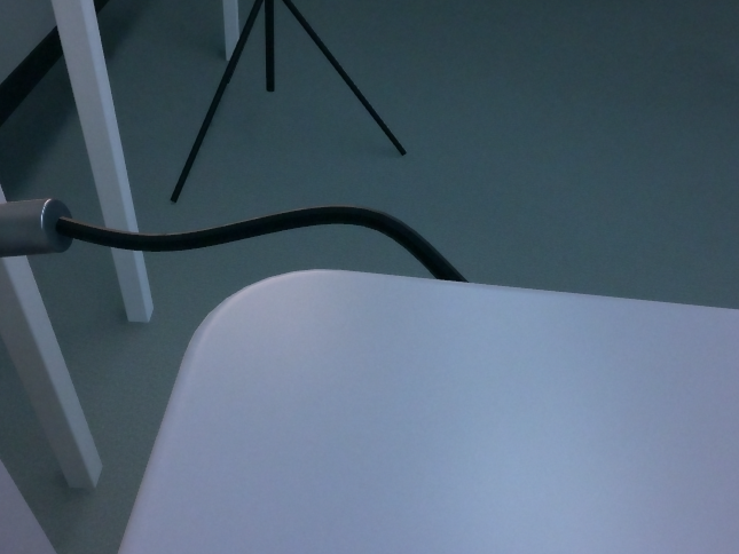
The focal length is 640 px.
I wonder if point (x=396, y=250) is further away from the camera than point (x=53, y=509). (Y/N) Y
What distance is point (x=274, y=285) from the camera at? 5.7 inches
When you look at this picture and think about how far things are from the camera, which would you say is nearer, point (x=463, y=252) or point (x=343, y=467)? point (x=343, y=467)
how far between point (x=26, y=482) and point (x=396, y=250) 33.2 inches
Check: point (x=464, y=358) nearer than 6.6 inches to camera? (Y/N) Y
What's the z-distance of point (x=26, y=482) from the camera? 37.4 inches
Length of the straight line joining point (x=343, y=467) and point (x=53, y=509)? 38.7 inches
